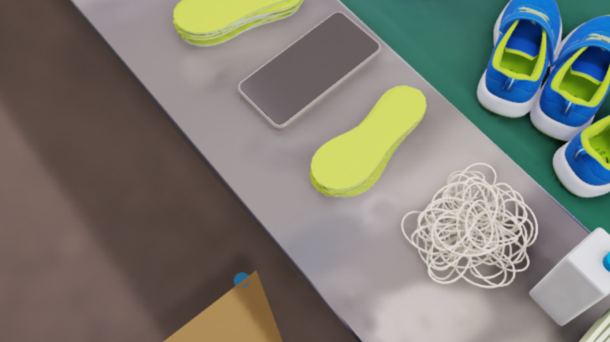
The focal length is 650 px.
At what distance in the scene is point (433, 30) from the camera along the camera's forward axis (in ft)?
2.572

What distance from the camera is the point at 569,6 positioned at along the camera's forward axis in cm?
79.1

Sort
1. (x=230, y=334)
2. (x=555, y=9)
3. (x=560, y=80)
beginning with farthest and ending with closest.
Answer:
(x=230, y=334) → (x=555, y=9) → (x=560, y=80)

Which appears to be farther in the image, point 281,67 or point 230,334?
point 230,334

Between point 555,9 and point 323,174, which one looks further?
point 555,9

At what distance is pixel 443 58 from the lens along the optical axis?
2.510 feet

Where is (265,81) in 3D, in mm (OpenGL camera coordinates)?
(-44, 100, -717)

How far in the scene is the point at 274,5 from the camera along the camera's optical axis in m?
0.747

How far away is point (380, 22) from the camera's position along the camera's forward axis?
0.793m

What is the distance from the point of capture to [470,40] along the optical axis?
775 millimetres

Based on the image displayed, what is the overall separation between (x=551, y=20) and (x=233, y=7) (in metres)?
0.362

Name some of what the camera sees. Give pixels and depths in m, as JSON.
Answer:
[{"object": "white drink carton", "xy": [568, 299], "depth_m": 0.552}, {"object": "blue sneaker", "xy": [606, 166], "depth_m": 0.635}, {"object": "dark phone", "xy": [280, 96], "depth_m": 0.708}]

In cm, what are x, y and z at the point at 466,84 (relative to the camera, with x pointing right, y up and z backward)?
(18.7, 10.0, -74.8)

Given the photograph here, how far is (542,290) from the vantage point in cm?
58.2

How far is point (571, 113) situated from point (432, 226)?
199 millimetres

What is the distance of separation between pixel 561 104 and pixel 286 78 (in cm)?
29.2

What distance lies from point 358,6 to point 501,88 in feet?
0.713

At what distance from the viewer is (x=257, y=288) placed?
2.757 feet
